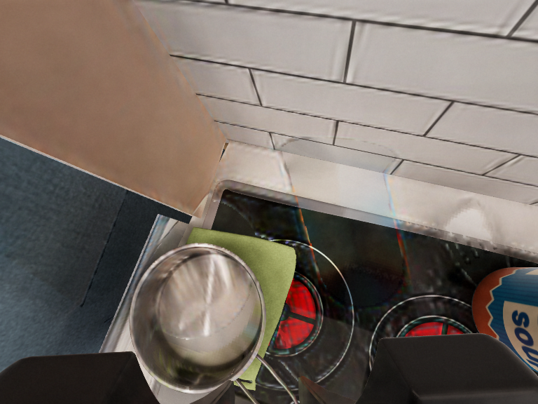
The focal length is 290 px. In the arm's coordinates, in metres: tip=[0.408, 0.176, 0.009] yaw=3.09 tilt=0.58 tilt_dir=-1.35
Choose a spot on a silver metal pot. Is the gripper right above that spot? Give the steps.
Silver metal pot: pixel (181, 344)
Spot straight below the gripper: (284, 342)
Offset right in the picture ~ -0.080 m
Offset up in the picture ~ 0.001 m
Picture right, in the arm's axes = (cos(yaw), sin(yaw)) = (cos(3.09), sin(3.09)) = (-0.999, 0.052)
Picture up, in the arm's axes = (-sin(yaw), cos(yaw)) = (-0.052, -0.999)
Move = offset right * picture right + offset up * picture up = -0.080 * (-0.999, 0.052) + 0.001 * (-0.052, -0.999) = (0.080, -0.005) m
Goal = tip + move = (0.408, 0.176) + (0.080, -0.005) = (0.488, 0.171) m
Distance to move = sqrt(0.080**2 + (-0.005)**2) = 0.080 m
Lined up (within 0.02 m)? 0.080 >= 0.02, so no
